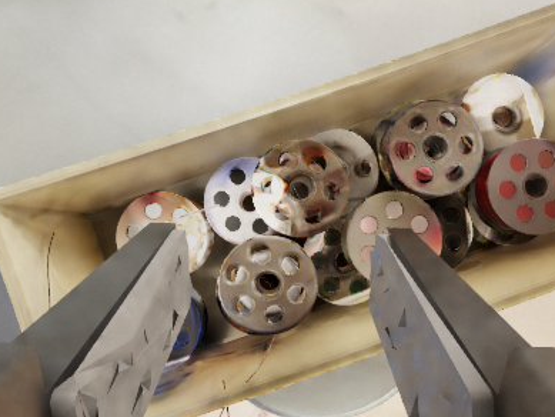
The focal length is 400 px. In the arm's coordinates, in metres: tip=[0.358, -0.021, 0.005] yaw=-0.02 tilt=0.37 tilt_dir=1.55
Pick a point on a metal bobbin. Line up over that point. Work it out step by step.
Metal bobbin: pixel (286, 303)
Spot straight below the gripper: (281, 257)
Gap right in the image ≈ 0.001 m
Gap up in the image ≈ -0.012 m
Image right, in the arm's axes = (cos(yaw), sin(yaw)) = (cos(-0.02), sin(-0.02)) = (1.000, -0.020)
Image up, in the arm's axes = (-sin(yaw), cos(yaw)) = (0.020, 1.000)
Move = gap right × image right + gap up × image up = 0.001 × (1.000, -0.020) + (-0.012) × (0.020, 1.000) = (0.001, -0.012) m
New position = tip + move = (0.358, -0.021) + (0.001, -0.012) = (0.359, -0.033) m
Length of the move = √(0.001² + (-0.012)²) = 0.012 m
Already lined up (within 0.02 m)? 0.012 < 0.02, so yes
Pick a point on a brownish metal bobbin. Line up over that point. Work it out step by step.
Brownish metal bobbin: pixel (300, 172)
Spot straight below the gripper: (281, 257)
Gap right in the image ≈ 0.004 m
Gap up in the image ≈ 0.023 m
Image right, in the arm's axes = (cos(yaw), sin(yaw)) = (cos(-0.02), sin(-0.02)) = (1.000, -0.020)
Image up, in the arm's axes = (-sin(yaw), cos(yaw)) = (0.020, 1.000)
Move = gap right × image right + gap up × image up = 0.004 × (1.000, -0.020) + 0.023 × (0.020, 1.000) = (0.004, 0.023) m
New position = tip + move = (0.358, -0.021) + (0.004, 0.023) = (0.362, 0.002) m
Length of the move = √(0.004² + 0.023²) = 0.023 m
Already lined up (within 0.02 m)? 0.023 ≥ 0.02, so no
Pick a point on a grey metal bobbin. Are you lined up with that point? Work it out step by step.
Grey metal bobbin: pixel (417, 164)
Spot straight below the gripper: (281, 257)
Gap right in the image ≈ 0.035 m
Gap up in the image ≈ 0.026 m
Image right, in the arm's axes = (cos(yaw), sin(yaw)) = (cos(-0.02), sin(-0.02)) = (1.000, -0.020)
Image up, in the arm's axes = (-sin(yaw), cos(yaw)) = (0.020, 1.000)
Move = gap right × image right + gap up × image up = 0.035 × (1.000, -0.020) + 0.026 × (0.020, 1.000) = (0.036, 0.025) m
New position = tip + move = (0.358, -0.021) + (0.036, 0.025) = (0.394, 0.004) m
Length of the move = √(0.036² + 0.025²) = 0.044 m
Lined up (within 0.02 m)? 0.044 ≥ 0.02, so no
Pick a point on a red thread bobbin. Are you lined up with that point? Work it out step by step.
Red thread bobbin: pixel (507, 196)
Spot straight below the gripper: (281, 257)
Gap right in the image ≈ 0.061 m
Gap up in the image ≈ 0.018 m
Image right, in the arm's axes = (cos(yaw), sin(yaw)) = (cos(-0.02), sin(-0.02)) = (1.000, -0.020)
Image up, in the arm's axes = (-sin(yaw), cos(yaw)) = (0.020, 1.000)
Move = gap right × image right + gap up × image up = 0.061 × (1.000, -0.020) + 0.018 × (0.020, 1.000) = (0.061, 0.017) m
New position = tip + move = (0.358, -0.021) + (0.061, 0.017) = (0.419, -0.004) m
Length of the move = √(0.061² + 0.017²) = 0.063 m
Lined up (within 0.02 m)? 0.063 ≥ 0.02, so no
